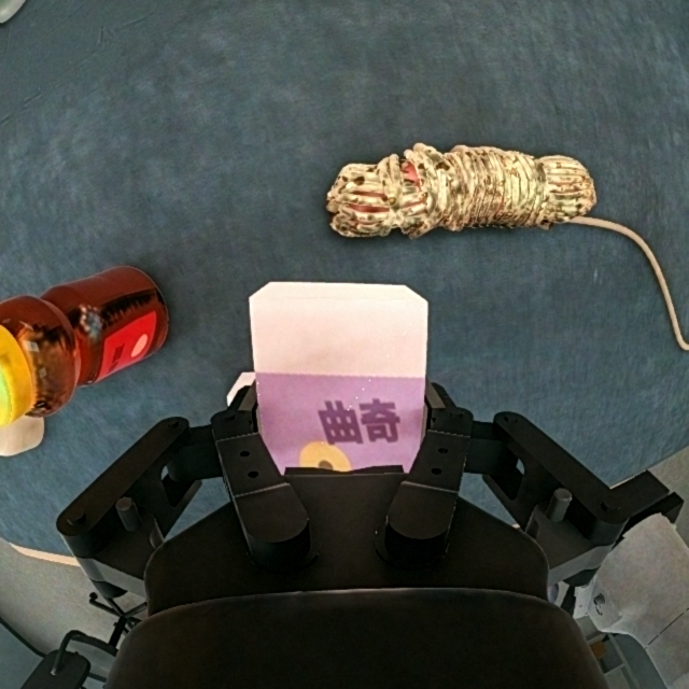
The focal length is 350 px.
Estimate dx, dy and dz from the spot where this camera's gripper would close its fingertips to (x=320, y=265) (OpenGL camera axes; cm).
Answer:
(-1.4, 7.2, -6.5)

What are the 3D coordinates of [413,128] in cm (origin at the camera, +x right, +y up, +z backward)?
(4.4, 13.7, -19.4)

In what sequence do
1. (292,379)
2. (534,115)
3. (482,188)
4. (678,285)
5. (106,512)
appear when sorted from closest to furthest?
(106,512)
(292,379)
(482,188)
(534,115)
(678,285)

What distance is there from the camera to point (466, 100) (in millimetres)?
187

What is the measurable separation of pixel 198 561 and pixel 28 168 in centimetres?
32.5

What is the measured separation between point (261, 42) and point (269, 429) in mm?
238

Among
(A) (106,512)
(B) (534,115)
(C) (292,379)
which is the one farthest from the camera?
(B) (534,115)

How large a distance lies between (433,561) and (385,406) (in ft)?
0.230

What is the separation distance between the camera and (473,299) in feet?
0.748

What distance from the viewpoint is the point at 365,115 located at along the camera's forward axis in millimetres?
191

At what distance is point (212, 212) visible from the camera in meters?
0.207

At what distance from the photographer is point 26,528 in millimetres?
304

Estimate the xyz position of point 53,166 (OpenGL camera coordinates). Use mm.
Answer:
(-228, 140, -186)

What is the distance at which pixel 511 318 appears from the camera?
232 millimetres

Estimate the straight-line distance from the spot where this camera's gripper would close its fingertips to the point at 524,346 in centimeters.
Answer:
16.1

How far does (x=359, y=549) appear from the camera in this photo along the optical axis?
0.200 feet

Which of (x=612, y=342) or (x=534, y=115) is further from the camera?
(x=612, y=342)

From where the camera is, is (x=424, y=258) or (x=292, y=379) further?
(x=424, y=258)

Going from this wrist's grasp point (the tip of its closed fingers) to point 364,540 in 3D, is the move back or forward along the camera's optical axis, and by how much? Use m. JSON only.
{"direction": "back", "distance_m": 0.091}

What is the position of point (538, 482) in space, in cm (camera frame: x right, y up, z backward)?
(5.3, -3.8, -8.2)

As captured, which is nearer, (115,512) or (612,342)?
(115,512)

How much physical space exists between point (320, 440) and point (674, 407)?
400 mm

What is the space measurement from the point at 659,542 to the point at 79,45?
779 mm

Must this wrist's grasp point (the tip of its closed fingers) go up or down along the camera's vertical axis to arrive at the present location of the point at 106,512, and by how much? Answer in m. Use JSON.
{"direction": "down", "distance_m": 0.016}

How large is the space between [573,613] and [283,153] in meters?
0.672

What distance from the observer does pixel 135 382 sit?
240mm

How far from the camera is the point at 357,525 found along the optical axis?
0.068 metres
